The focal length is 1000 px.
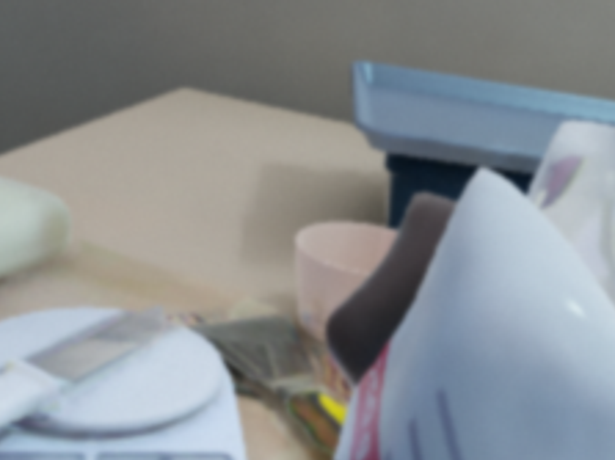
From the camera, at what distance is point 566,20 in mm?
1274

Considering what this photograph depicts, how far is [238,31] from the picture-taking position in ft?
4.643

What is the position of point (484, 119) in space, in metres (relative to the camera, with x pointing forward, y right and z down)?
(0.985, 0.175, -0.108)

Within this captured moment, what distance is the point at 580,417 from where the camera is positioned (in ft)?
0.528

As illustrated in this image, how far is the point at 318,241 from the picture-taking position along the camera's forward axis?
769 millimetres

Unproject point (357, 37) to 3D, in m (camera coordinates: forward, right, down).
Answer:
(1.366, 0.070, -0.255)

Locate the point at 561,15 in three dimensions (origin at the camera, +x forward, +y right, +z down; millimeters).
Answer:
(1274, 324, -272)

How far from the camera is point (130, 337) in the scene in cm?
60.6

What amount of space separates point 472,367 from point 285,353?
0.526 meters

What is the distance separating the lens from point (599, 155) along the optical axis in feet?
1.481

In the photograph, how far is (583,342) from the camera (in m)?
0.163

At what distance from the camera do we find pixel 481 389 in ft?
0.541

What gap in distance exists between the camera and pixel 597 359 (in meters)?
0.162
